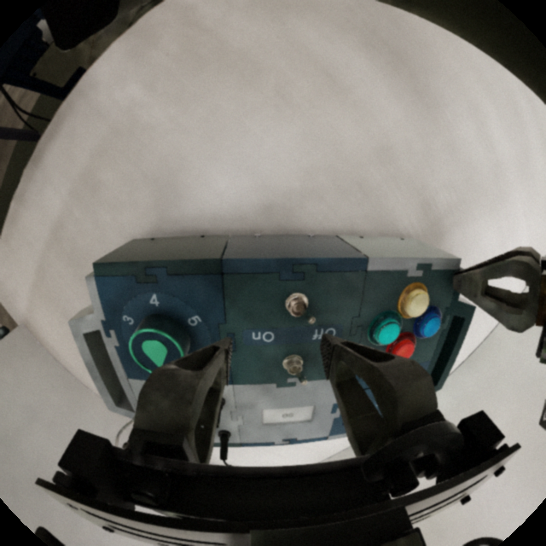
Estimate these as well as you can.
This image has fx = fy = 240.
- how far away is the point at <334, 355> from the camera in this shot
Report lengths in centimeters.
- 12.1 centimeters
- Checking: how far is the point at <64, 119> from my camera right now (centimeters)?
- 16.7 centimeters
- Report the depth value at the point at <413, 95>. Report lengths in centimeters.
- 19.5 centimeters
